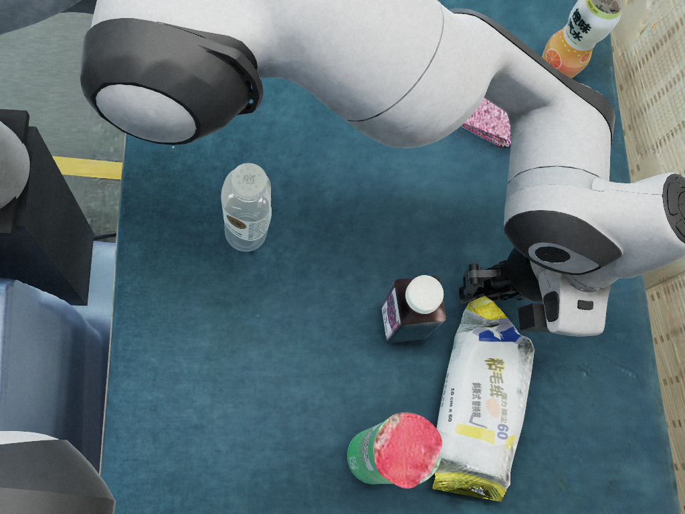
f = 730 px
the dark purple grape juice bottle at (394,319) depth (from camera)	86 cm
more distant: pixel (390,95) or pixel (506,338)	Pixel (506,338)
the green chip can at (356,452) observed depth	82 cm
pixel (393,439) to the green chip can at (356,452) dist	13 cm
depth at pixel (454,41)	52 cm
